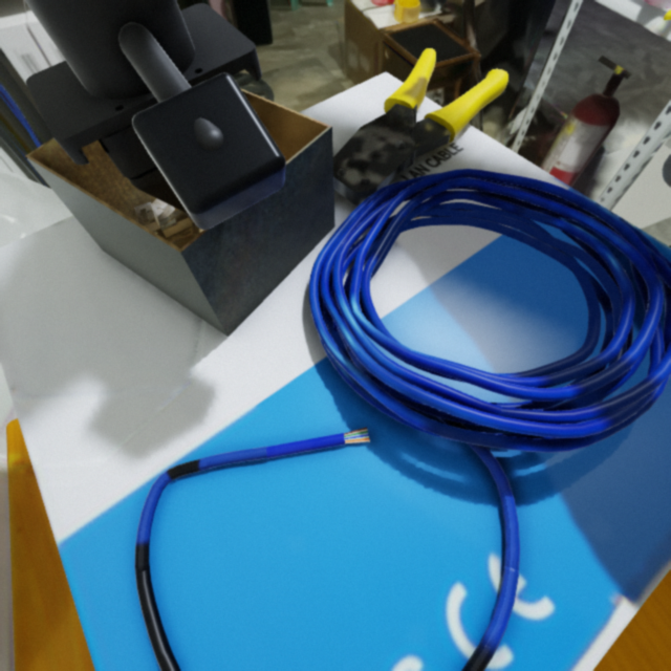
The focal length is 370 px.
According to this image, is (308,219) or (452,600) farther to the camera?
(308,219)

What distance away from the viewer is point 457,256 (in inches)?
10.20

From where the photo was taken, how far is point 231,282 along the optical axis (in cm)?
20.6

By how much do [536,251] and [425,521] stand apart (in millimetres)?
195

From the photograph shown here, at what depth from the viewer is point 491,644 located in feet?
0.50

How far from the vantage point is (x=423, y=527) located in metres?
0.18

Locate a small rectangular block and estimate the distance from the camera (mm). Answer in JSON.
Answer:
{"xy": [168, 224], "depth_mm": 270}

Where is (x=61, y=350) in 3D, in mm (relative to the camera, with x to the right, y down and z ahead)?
(-171, 9, 231)

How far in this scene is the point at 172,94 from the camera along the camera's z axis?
13.8 cm

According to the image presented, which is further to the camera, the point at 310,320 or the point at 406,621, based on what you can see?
the point at 310,320

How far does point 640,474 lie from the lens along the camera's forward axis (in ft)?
0.61

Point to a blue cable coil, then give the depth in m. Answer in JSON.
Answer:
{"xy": [604, 417], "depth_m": 0.165}

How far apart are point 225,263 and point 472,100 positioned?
0.27m

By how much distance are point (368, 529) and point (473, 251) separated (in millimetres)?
192

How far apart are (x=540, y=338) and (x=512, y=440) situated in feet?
0.28

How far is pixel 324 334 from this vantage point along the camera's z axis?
21.3 centimetres

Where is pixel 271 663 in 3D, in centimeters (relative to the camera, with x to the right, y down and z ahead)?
(-2.7, 13.6, 15.4)

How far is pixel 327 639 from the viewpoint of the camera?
158mm

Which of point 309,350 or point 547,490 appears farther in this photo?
point 309,350
